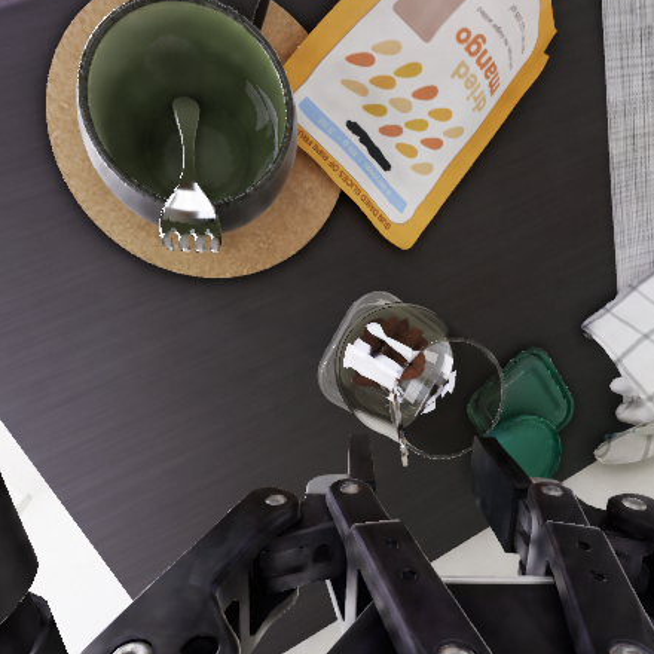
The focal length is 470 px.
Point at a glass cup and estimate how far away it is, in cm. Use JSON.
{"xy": [465, 399], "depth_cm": 31.4}
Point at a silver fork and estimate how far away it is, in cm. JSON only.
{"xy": [180, 211], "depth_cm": 19.7}
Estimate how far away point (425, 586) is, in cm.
8.1
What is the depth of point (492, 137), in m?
0.367
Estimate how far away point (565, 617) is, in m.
0.084
